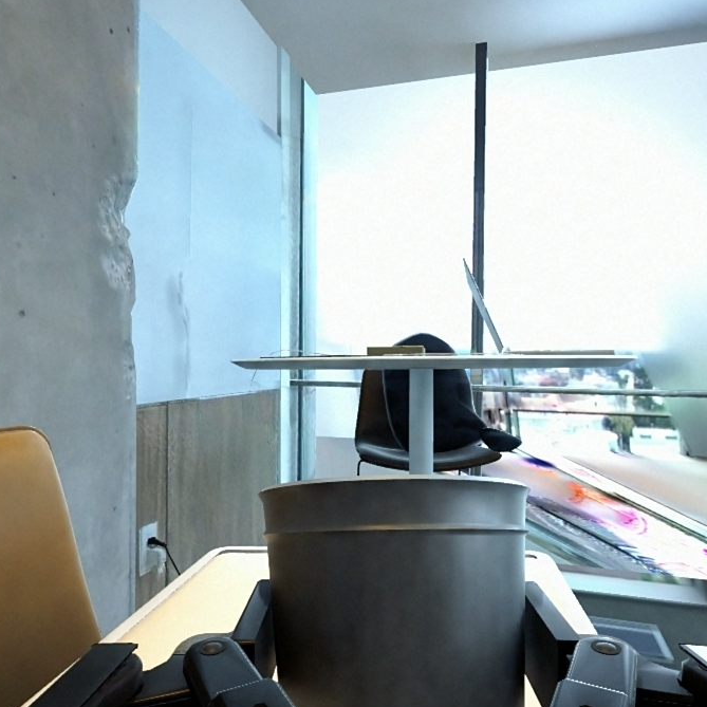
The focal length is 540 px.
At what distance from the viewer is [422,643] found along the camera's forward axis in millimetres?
116

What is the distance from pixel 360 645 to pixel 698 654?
68 mm

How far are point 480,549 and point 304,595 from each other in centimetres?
4.2

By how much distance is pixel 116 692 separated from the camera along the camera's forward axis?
9.8 cm

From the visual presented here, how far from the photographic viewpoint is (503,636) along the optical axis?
12.4 cm

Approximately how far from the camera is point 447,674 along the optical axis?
115 mm

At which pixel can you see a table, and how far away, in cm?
(423, 463), 128.2 cm

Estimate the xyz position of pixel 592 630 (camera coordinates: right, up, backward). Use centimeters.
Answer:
(13.0, -15.1, -28.9)

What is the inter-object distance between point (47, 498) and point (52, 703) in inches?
14.49

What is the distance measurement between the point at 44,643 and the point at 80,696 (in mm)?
369

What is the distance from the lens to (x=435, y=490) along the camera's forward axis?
12.3cm

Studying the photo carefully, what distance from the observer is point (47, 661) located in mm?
383

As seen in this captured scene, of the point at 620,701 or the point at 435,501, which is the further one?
the point at 435,501

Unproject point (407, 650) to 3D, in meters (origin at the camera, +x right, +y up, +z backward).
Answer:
(0.012, -0.064, -0.115)

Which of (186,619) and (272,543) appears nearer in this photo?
(272,543)

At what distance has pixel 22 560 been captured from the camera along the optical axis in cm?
37.8

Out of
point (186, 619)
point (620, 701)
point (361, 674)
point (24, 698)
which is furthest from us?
point (24, 698)

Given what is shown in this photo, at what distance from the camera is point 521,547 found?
137 mm
